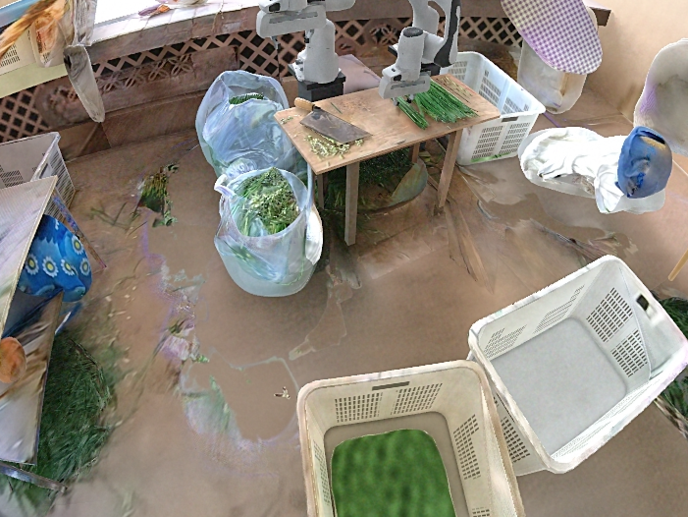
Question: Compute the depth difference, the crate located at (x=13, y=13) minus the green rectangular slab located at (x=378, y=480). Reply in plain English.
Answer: The depth gap between the green rectangular slab located at (x=378, y=480) and the farther crate located at (x=13, y=13) is 0.6 feet.

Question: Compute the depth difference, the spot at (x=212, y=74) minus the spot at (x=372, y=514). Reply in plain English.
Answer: The depth gap between the spot at (x=372, y=514) and the farther spot at (x=212, y=74) is 3.4 feet.

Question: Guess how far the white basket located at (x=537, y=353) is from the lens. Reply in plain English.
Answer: The white basket located at (x=537, y=353) appears at a camera distance of 4.5 feet.

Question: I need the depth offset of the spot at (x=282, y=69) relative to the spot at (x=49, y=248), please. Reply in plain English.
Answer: Along the optical axis, the spot at (x=282, y=69) is offset behind the spot at (x=49, y=248) by 2.9 feet.

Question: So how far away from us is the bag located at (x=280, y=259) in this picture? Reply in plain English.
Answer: The range from the camera to the bag located at (x=280, y=259) is 4.2 feet.

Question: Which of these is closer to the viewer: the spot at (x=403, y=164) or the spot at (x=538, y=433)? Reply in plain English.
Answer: Between the spot at (x=403, y=164) and the spot at (x=538, y=433), the lens is nearest to the spot at (x=538, y=433).

